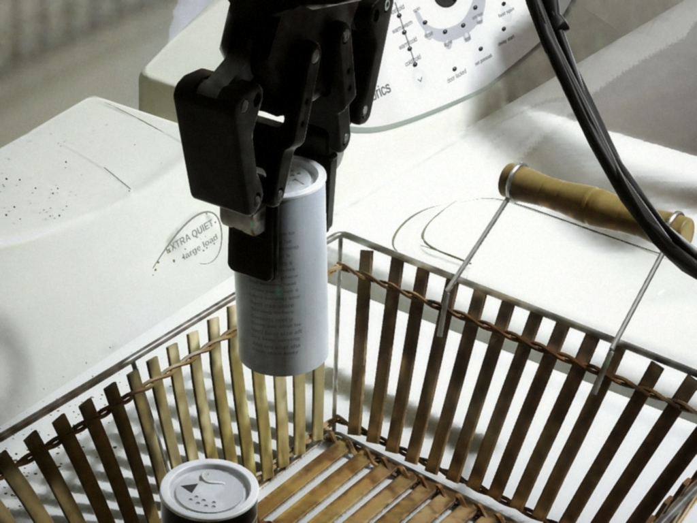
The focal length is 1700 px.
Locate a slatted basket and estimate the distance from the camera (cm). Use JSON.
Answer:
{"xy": [608, 217], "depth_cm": 85.5}

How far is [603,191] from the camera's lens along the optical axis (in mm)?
862

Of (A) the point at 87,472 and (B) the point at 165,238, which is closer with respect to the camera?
(A) the point at 87,472

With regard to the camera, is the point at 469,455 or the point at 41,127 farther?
the point at 41,127

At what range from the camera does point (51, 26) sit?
4.649ft

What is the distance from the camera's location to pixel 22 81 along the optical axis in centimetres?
140.5

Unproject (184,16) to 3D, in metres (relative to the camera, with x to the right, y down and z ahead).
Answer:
(-0.153, -0.227, 1.581)

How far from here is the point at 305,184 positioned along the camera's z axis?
71.1 centimetres

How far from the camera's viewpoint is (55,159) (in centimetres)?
103.6

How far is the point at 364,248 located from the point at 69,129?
201 millimetres

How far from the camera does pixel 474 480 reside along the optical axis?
2.824ft

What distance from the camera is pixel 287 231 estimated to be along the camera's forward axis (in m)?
0.707

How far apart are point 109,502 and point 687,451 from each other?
0.287 metres

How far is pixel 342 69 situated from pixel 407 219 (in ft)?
1.416

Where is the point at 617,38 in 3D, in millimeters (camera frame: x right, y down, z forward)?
(223, -185, 1415)

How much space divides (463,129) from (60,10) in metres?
0.385

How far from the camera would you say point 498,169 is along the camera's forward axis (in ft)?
3.914

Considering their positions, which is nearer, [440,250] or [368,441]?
[368,441]
